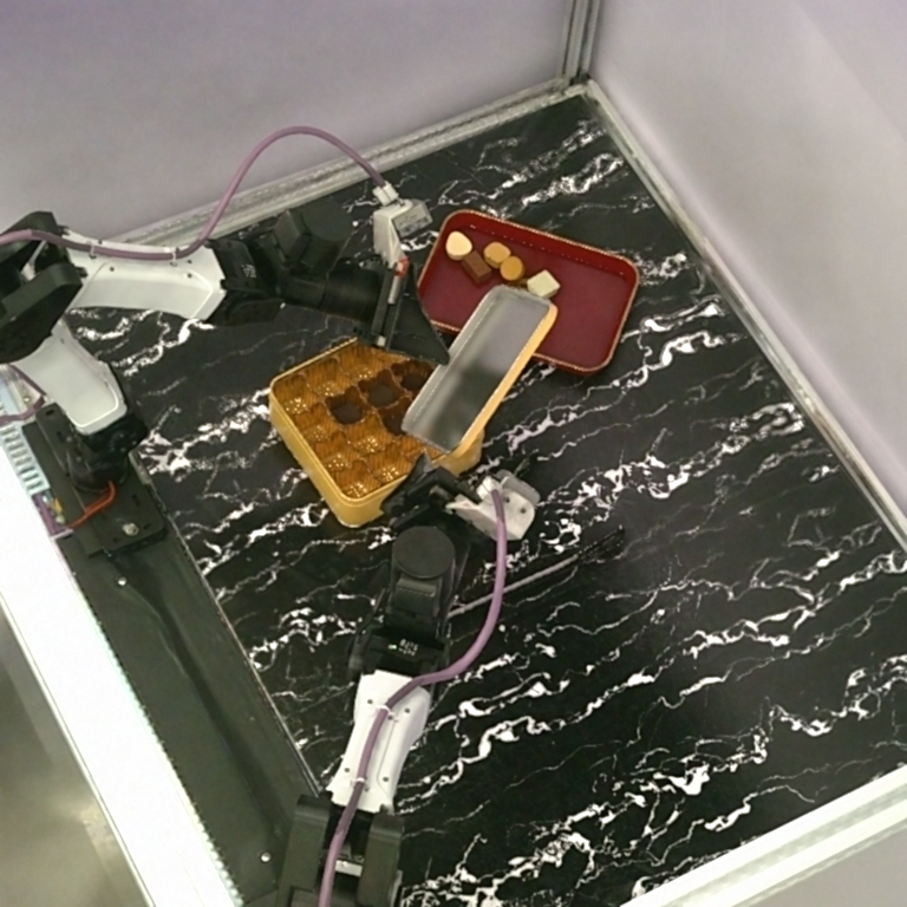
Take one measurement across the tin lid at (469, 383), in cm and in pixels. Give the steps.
Physical size ≈ 19.2 cm
Opposite edges: (427, 446), (531, 291)
Apparent size = √((531 − 427)² + (446 − 291)²) = 187 px
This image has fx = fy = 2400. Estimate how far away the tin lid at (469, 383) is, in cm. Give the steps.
Depth = focal length × physical size ÷ apparent size = 2400 × 19.2 ÷ 187 = 246.4 cm
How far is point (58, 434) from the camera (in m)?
2.647
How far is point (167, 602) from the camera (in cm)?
256.5
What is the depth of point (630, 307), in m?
2.802
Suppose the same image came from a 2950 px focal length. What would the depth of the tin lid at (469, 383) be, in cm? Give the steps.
Depth = focal length × physical size ÷ apparent size = 2950 × 19.2 ÷ 187 = 302.9 cm
